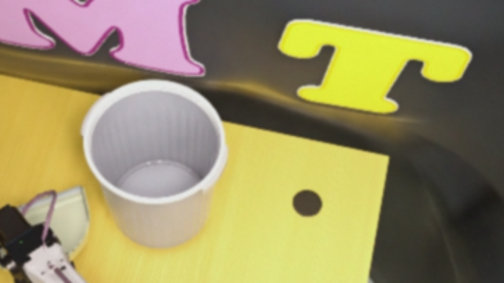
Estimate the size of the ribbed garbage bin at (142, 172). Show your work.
Physical span ≈ 31.0 cm
Opposite edges: (127, 83), (195, 234)
Span in pixels = sqrt((195 - 127)^2 + (234 - 83)^2) = 166 px
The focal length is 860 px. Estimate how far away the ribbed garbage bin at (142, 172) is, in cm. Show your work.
Depth = focal length * physical span / span in pixels = 860 * 31.0 / 166 = 160.6 cm
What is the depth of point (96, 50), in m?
1.40
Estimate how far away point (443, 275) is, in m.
1.96
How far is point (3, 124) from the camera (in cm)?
173.9
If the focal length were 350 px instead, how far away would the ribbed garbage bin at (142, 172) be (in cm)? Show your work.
Depth = focal length * physical span / span in pixels = 350 * 31.0 / 166 = 65.4 cm
